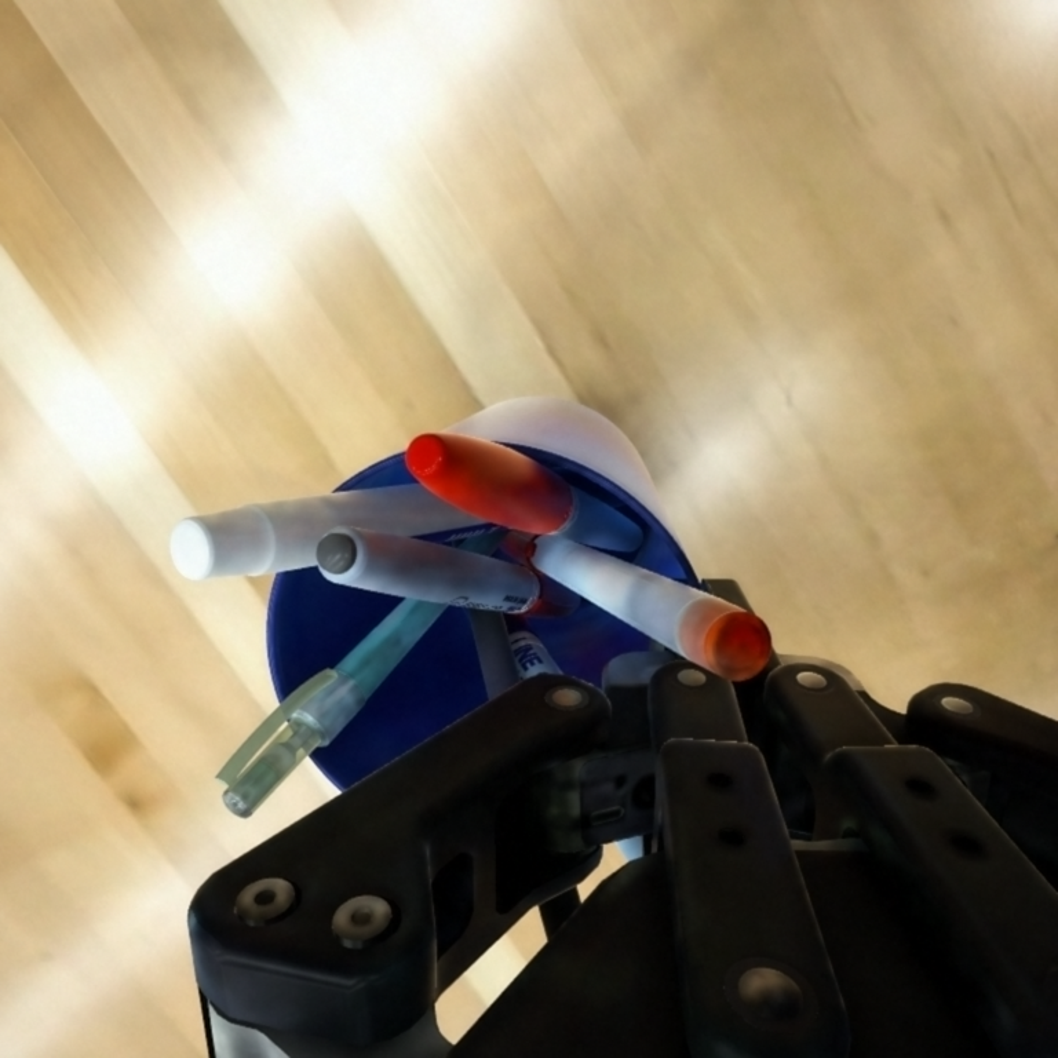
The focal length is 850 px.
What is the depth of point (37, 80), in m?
0.257
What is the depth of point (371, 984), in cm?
7.2
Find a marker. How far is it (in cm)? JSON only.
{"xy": [474, 573], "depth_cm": 15.1}
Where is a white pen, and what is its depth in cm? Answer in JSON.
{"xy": [657, 606], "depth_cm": 10.7}
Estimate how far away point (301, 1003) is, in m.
0.074
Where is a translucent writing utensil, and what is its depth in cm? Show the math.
Position in the image: (314, 703)
Opposite edges: (309, 679), (349, 719)
Size in pixels = sqrt((349 - 309)^2 + (719 - 679)^2) = 57 px
Actual size: about 1.1 cm
Distance from the camera = focal length * actual size / size in pixels = 850 * 1.1 / 57 = 16.4 cm
